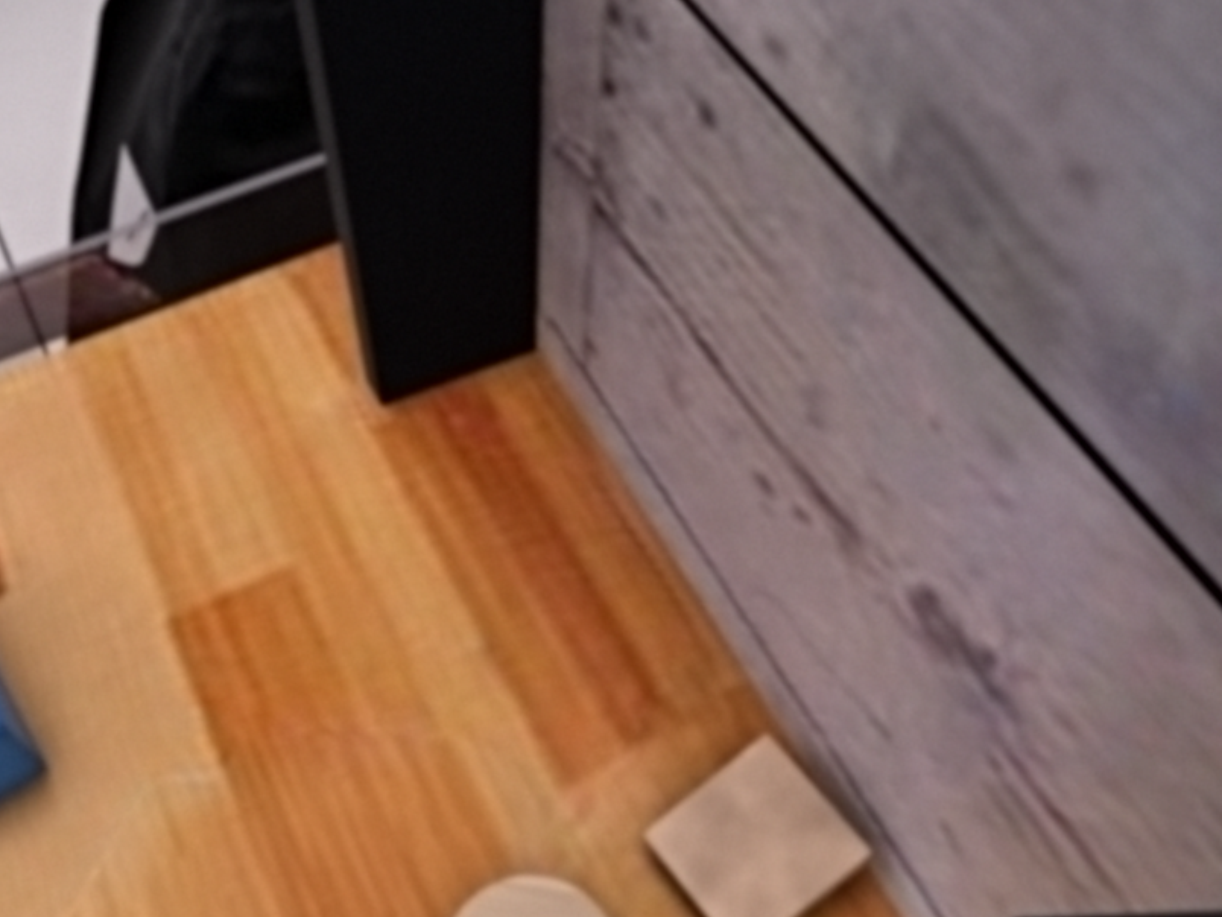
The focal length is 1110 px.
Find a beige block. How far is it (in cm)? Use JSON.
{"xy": [769, 878], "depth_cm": 20.8}
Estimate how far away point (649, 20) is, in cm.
17.1
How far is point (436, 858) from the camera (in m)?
0.225
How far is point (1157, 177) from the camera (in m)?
0.099
